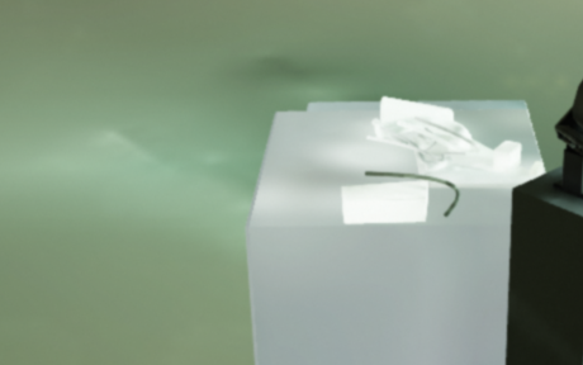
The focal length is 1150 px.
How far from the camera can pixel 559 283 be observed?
1556mm

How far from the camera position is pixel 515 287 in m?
1.629

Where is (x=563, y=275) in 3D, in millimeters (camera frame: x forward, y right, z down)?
(1546, 371, 127)

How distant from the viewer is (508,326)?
1664 mm

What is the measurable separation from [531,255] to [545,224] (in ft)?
0.195

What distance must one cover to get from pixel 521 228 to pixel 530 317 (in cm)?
13.6

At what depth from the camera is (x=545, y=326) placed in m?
1.603

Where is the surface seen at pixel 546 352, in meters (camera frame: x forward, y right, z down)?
(1.618, 0.365, 0.244)

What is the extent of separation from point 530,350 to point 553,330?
65 millimetres

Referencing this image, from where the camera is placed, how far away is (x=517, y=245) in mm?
1599

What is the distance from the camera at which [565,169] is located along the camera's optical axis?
5.041ft

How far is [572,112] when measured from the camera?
5.085 feet

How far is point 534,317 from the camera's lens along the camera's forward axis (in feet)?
5.303

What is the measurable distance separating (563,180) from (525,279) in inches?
6.22

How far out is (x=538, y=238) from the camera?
1564 millimetres

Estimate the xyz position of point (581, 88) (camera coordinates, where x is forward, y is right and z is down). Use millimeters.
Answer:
(1525, 391, -127)
